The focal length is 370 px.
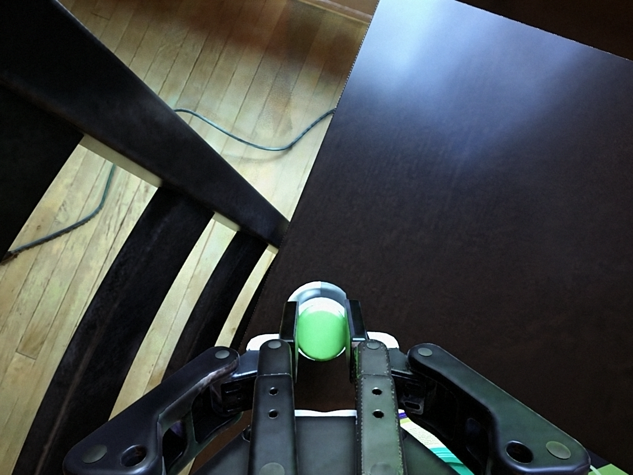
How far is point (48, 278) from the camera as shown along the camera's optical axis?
42.42 inches

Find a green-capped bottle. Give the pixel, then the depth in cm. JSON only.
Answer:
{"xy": [325, 329], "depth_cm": 17.5}

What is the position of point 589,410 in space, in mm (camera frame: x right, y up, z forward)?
(236, -150, 323)

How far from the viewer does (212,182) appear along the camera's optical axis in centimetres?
25.9

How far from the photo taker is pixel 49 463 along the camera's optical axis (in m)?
0.22

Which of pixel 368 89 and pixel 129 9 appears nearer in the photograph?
pixel 368 89

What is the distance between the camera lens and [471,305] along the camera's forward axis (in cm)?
33.6

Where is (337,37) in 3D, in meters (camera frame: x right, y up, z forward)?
(0.065, 0.633, 1.188)

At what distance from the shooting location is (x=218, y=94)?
1.16 m

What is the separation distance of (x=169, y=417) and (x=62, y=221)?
121.9 centimetres

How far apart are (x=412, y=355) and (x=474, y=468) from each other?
0.04 metres

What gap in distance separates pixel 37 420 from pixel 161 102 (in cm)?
20.2

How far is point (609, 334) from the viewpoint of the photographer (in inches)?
13.07

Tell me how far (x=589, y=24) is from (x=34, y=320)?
1680 millimetres

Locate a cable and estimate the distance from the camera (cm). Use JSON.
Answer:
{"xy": [329, 112], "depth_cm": 114.1}

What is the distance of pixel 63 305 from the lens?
3.499 feet

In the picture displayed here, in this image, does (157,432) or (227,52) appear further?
(227,52)

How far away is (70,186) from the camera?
1.12m

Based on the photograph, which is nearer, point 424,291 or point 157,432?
point 157,432
